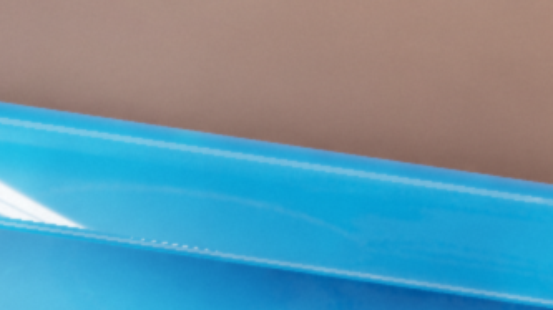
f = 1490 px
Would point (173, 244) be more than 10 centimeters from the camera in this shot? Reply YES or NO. YES
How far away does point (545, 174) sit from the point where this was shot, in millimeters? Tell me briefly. Along the camera's viewing axis, point (545, 174) is 254 millimeters out.
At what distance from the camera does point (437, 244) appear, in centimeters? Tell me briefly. In camera coordinates, point (437, 244) has a depth of 21.7 centimeters.
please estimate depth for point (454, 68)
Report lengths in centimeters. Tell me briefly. The z-distance from the camera to point (454, 68) is 24.7 centimeters.
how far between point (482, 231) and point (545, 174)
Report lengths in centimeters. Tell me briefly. Going straight from point (482, 231) to point (545, 174) covers 4.1 centimeters.
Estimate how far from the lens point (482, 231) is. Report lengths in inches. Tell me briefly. Looking through the camera, point (482, 231) is about 8.5 inches away.
